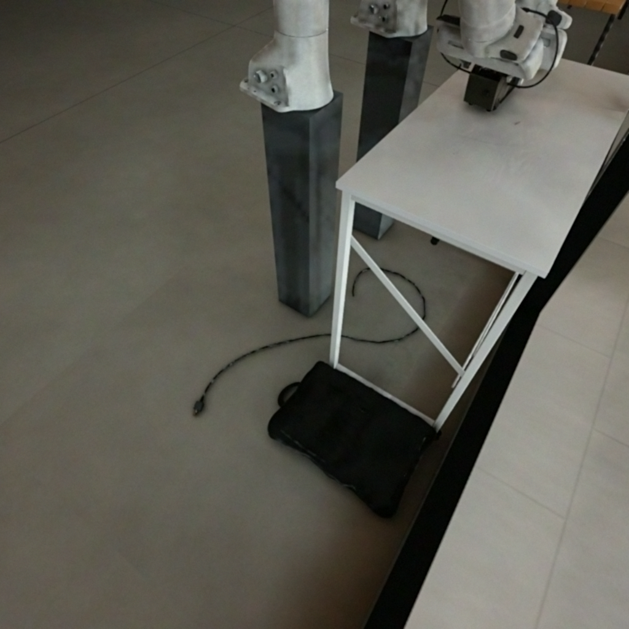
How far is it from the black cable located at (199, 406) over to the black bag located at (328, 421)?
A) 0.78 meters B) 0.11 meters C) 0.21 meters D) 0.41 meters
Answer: D) 0.41 meters
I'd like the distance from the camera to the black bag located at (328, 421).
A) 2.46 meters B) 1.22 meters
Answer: B) 1.22 meters
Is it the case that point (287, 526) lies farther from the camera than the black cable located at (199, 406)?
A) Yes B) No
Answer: B) No
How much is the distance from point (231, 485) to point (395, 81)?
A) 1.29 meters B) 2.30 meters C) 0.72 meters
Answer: A) 1.29 meters
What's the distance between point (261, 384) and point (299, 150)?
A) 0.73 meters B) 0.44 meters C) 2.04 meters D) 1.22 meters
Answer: A) 0.73 meters
